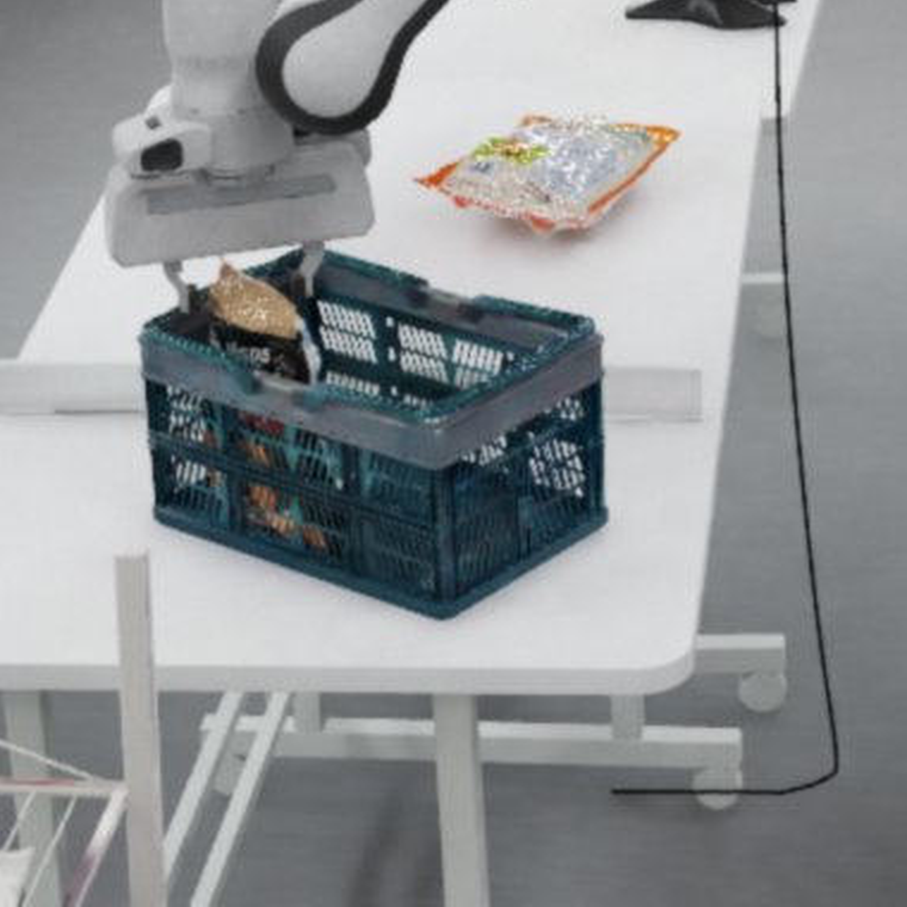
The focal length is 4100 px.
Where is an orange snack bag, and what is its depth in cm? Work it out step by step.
Pixel: (562, 180)
Endpoints: (427, 175), (641, 175)
Apparent size = 641 − 427 = 214 px
Actual size ≈ 19.5 cm
Distance from the camera = focal length × actual size / apparent size = 4100 × 19.5 / 214 = 373.6 cm
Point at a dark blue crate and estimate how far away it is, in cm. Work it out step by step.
Pixel: (414, 528)
Endpoints: (141, 372), (603, 491)
Apparent size = √((603 − 141)² + (491 − 372)²) = 477 px
Actual size ≈ 36.1 cm
Distance from the camera = focal length × actual size / apparent size = 4100 × 36.1 / 477 = 310.3 cm
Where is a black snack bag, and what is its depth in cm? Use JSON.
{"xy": [270, 340], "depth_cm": 303.4}
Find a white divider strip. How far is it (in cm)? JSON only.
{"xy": [122, 387], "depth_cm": 334.2}
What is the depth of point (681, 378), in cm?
327.8
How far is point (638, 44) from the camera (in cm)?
423.9
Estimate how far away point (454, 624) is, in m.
2.991
